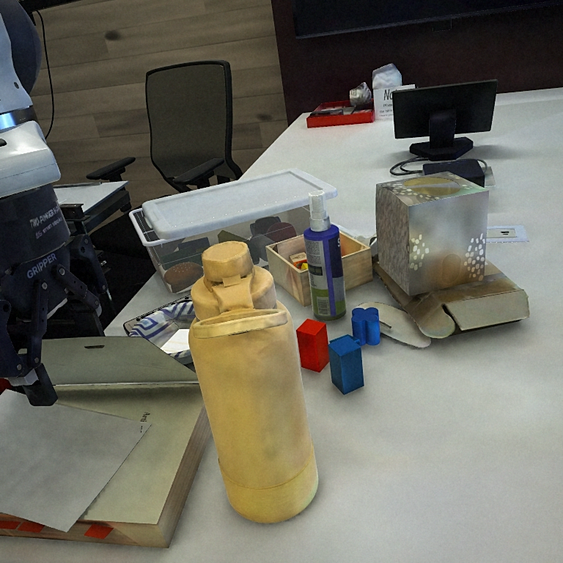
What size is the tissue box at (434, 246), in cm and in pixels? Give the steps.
True size ≈ 16.7 cm
Endpoints: (429, 174), (438, 289)
Size in pixels = √((438 - 429)² + (289 - 174)²) = 115 px
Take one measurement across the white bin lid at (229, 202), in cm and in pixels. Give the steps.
True size ≈ 33.9 cm
Endpoints: (146, 222), (324, 181)
Size in pixels = √((324 - 146)² + (222 - 181)²) = 183 px
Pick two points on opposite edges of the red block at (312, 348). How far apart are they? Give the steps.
True size ≈ 6.9 cm
Endpoints: (309, 319), (316, 371)
Size in pixels = √((316 - 309)² + (371 - 319)²) = 52 px
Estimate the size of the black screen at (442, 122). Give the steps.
True size ≈ 25.5 cm
Endpoints: (394, 128), (492, 117)
Size in pixels = √((492 - 394)² + (128 - 117)²) = 99 px
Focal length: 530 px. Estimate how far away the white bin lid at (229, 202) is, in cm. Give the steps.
Depth = focal length · true size / size in pixels = 530 · 33.9 / 183 = 98.2 cm
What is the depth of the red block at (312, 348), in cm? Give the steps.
Depth = focal length · true size / size in pixels = 530 · 6.9 / 52 = 70.3 cm
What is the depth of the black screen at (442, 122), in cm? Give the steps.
Depth = focal length · true size / size in pixels = 530 · 25.5 / 99 = 136.5 cm
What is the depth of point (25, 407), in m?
0.63
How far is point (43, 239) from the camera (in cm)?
38.8
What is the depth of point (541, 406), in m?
0.58
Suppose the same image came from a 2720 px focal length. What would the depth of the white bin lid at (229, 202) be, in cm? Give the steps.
Depth = focal length · true size / size in pixels = 2720 · 33.9 / 183 = 503.9 cm
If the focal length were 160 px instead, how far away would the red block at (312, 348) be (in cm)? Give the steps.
Depth = focal length · true size / size in pixels = 160 · 6.9 / 52 = 21.2 cm
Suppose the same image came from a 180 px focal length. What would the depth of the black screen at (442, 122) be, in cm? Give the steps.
Depth = focal length · true size / size in pixels = 180 · 25.5 / 99 = 46.4 cm
